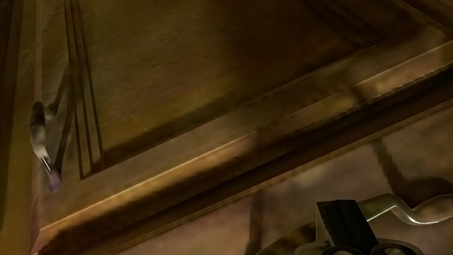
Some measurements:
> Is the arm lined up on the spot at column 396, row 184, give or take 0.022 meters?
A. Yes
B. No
B
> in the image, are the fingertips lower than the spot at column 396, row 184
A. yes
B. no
A
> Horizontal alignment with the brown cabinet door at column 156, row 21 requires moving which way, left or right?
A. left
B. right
A
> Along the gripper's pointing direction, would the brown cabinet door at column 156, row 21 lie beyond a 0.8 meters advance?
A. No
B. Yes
A
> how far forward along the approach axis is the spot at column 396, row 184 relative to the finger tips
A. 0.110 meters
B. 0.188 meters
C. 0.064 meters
C
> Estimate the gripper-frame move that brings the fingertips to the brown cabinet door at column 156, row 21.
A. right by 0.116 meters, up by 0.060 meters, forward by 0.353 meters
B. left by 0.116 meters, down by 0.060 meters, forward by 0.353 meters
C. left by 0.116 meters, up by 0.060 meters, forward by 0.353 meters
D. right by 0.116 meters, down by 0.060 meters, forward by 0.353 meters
C
